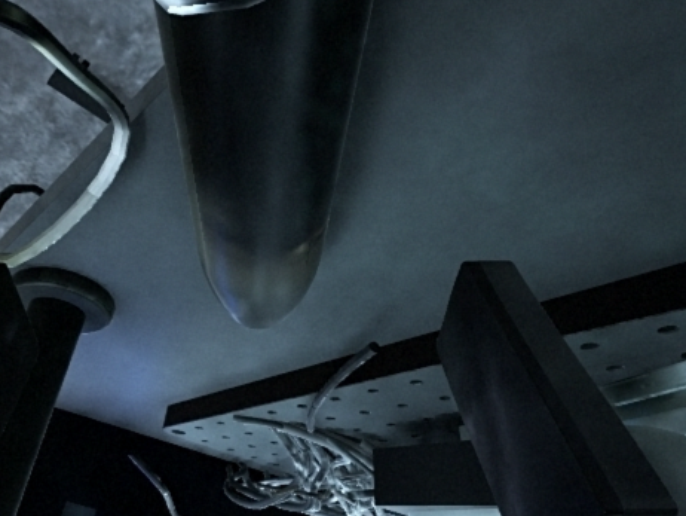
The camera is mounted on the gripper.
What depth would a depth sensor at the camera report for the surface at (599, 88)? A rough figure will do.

about 13 cm

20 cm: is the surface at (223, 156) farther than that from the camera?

nope

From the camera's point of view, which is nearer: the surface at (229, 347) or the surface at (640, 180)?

the surface at (640, 180)

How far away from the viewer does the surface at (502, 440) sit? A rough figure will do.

about 7 cm

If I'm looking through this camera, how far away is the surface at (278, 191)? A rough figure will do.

about 10 cm

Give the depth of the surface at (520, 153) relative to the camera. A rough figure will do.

about 14 cm

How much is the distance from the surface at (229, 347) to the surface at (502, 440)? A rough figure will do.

about 21 cm

